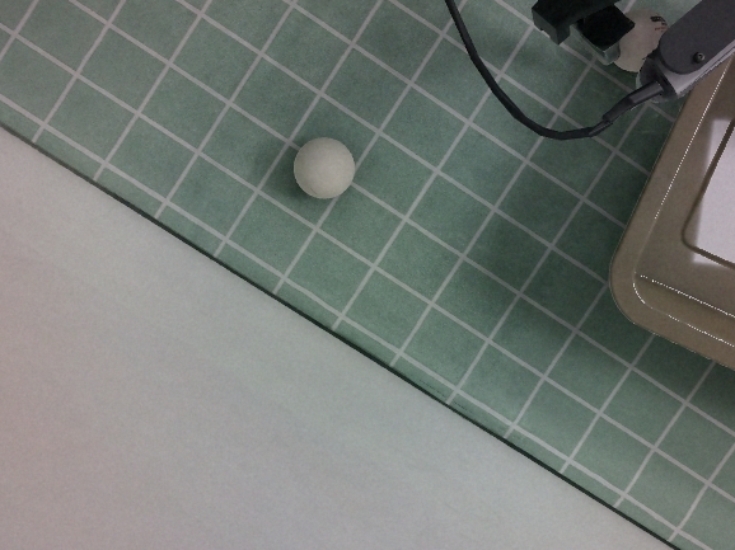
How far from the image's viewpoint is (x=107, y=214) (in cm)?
47.4

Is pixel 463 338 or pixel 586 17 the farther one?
pixel 463 338

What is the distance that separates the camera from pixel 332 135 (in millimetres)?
542

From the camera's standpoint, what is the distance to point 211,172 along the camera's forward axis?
0.540m

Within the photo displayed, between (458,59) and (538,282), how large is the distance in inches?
6.47

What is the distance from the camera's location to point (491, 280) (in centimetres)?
55.4

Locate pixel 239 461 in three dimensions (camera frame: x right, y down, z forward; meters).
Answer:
(-0.038, 0.055, 0.235)

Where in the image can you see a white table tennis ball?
[324, 167]

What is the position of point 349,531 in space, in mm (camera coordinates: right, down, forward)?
(-5, 76, 236)

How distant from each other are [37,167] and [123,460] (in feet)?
1.116

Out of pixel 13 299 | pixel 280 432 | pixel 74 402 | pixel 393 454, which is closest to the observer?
pixel 74 402

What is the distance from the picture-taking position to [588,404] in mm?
565

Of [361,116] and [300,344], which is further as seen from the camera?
[361,116]

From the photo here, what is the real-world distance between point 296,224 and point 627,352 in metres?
0.250

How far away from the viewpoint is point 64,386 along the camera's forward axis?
21.0 centimetres

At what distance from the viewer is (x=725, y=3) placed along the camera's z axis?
0.359 meters

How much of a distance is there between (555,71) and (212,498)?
428 mm

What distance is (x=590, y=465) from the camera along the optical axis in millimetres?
566
